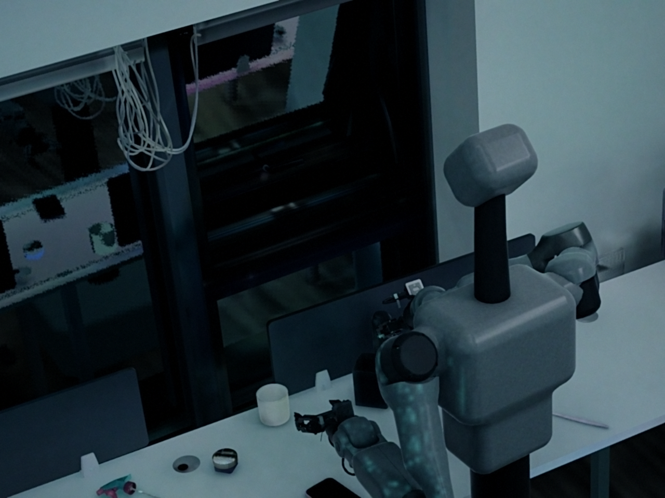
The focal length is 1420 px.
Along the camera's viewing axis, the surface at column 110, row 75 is 12 ft out.
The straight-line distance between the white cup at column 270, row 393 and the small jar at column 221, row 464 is 1 ft.
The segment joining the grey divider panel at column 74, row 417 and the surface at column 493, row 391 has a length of 4 ft.
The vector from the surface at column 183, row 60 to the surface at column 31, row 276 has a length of 2 ft.
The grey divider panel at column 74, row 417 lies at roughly 11 ft from the camera.
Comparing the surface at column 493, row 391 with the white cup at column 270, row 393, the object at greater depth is the white cup at column 270, row 393.
